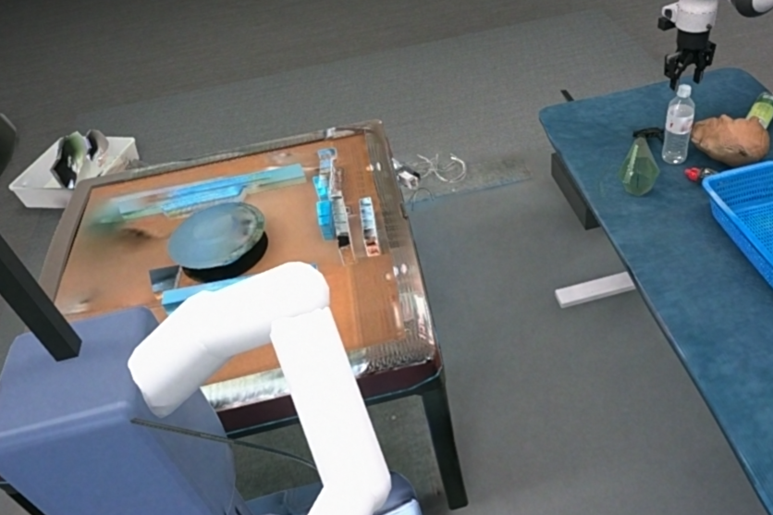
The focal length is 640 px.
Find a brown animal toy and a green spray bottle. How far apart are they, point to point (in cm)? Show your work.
Brown animal toy: pixel (717, 137), depth ≈ 169.5 cm
Green spray bottle: pixel (642, 175), depth ≈ 165.3 cm
Difference across the image ≈ 23.3 cm
Depth difference = 169.5 − 165.3 = 4.2 cm
Total distance = √(difference across the image² + depth difference²) = √(23.3² + 4.2²) = 23.7 cm
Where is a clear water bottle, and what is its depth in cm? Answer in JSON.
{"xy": [677, 136], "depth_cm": 171.8}
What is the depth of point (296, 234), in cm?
171.8
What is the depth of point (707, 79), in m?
2.096
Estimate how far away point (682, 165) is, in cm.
177.5
